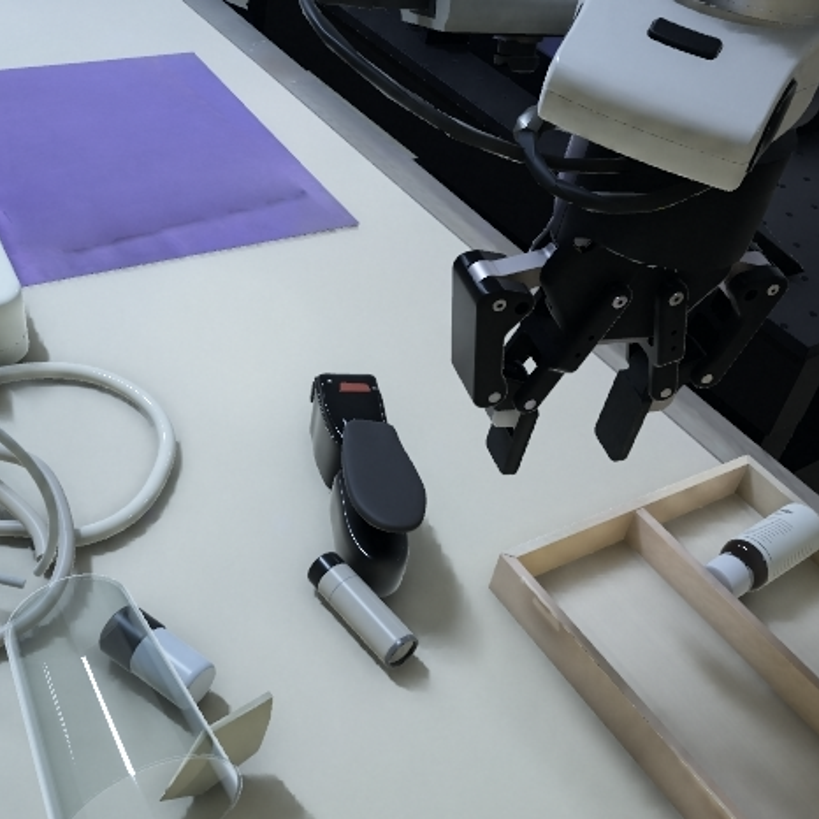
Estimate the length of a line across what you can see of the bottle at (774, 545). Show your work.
Physical size ≈ 2.7 cm
Edges: (759, 522), (790, 568)
Size in the image = sqrt((790 - 759)^2 + (568 - 522)^2) = 55 px
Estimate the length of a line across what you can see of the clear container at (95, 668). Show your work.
Physical size ≈ 9.1 cm
Edges: (21, 709), (272, 709)
Size in the image = 272 - 21 = 251 px
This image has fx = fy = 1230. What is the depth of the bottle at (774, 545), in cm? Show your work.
Distance = focal length * physical size / size in the image = 1230 * 2.7 / 55 = 60.4 cm
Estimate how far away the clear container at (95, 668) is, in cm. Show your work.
Distance = focal length * physical size / size in the image = 1230 * 9.1 / 251 = 44.6 cm
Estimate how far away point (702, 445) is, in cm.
71.2
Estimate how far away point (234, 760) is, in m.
0.48
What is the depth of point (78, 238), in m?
0.75
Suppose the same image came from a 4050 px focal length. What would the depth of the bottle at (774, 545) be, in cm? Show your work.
Distance = focal length * physical size / size in the image = 4050 * 2.7 / 55 = 198.8 cm
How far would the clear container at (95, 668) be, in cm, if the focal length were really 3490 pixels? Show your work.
Distance = focal length * physical size / size in the image = 3490 * 9.1 / 251 = 126.5 cm
